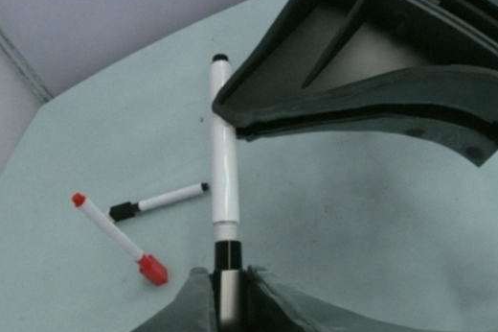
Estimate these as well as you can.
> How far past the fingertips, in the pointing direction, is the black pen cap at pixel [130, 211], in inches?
7 inches
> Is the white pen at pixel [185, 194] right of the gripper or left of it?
left
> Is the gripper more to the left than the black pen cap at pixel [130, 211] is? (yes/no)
no
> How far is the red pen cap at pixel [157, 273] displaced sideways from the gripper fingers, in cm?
4 centimetres to the left
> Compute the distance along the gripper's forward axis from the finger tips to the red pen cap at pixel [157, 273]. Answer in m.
0.09 metres
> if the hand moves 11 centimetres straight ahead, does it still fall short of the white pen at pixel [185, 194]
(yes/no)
yes
